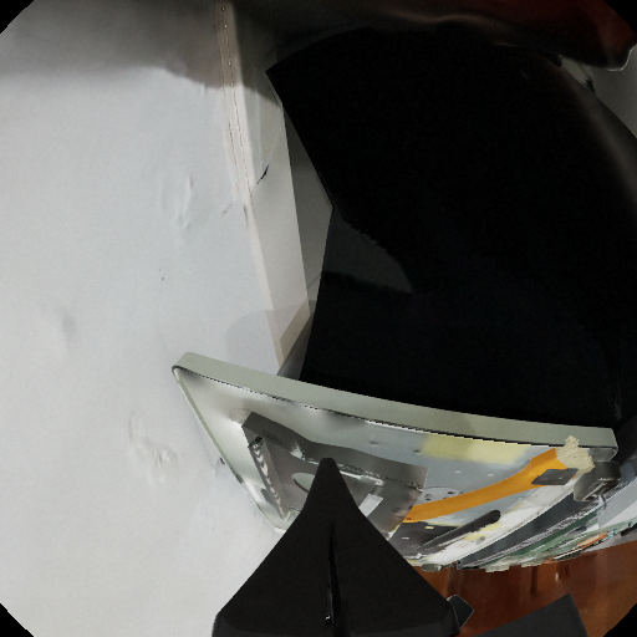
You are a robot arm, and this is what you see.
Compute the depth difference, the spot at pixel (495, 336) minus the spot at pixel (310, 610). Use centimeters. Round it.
9 centimetres.
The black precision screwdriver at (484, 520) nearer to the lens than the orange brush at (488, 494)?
No.
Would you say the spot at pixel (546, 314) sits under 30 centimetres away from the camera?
Yes.
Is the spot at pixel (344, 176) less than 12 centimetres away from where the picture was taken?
No.
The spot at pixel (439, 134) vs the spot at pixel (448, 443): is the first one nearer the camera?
No.
